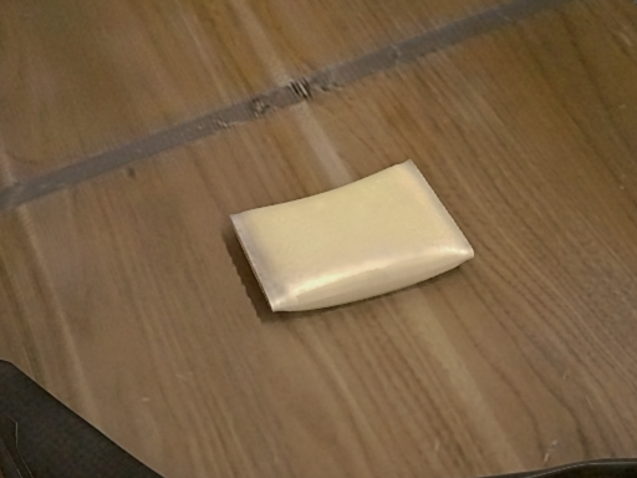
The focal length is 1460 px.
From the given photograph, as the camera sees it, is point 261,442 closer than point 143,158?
Yes

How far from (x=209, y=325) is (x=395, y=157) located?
5.98 inches

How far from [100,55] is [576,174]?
321 mm

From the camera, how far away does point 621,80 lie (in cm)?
85.3

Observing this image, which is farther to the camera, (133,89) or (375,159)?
(133,89)

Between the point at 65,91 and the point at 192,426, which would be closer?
the point at 192,426

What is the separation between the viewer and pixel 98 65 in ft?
3.040

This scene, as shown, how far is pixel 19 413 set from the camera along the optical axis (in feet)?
2.215

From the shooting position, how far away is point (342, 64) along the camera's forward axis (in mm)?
896

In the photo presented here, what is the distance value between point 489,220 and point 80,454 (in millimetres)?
257

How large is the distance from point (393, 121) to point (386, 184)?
3.31 inches

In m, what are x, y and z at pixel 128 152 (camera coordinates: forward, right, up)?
(0.868, -0.113, 0.051)

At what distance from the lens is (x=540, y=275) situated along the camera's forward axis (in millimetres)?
761

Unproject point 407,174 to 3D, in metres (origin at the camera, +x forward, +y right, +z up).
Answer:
(0.787, 0.048, 0.035)

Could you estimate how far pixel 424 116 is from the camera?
2.803 ft

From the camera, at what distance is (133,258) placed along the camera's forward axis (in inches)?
31.84

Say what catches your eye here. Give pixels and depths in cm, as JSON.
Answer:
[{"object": "small cream-coloured packet", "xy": [341, 243], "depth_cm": 75.8}]

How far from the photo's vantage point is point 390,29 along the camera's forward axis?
2.994 feet
